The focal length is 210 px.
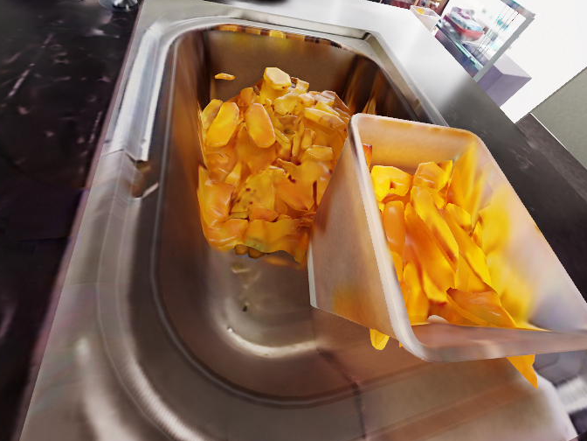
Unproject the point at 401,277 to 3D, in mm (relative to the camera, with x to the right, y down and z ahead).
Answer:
(75, 40, 145)

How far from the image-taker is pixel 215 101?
1.168 ft

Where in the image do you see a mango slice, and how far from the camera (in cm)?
(436, 182), 16.5 cm

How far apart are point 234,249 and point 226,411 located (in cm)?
19.7

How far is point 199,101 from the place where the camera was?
33.2 centimetres

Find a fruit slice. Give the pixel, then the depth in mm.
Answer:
(265, 133), 310 mm

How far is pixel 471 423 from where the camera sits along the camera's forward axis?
119mm

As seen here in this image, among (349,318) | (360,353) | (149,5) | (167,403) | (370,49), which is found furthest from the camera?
(370,49)

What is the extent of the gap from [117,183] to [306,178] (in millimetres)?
222

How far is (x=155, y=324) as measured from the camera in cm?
12.3

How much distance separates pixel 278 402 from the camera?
11.7cm

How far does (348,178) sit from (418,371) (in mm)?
140

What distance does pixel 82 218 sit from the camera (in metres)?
0.133

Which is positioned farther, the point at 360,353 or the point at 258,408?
the point at 360,353

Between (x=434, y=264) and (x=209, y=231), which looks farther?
(x=209, y=231)

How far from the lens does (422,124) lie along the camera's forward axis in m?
0.167

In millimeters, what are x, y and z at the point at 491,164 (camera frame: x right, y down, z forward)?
(153, -43, 162)

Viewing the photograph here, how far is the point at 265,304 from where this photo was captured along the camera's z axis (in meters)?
0.267

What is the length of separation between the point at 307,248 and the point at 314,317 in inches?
3.52
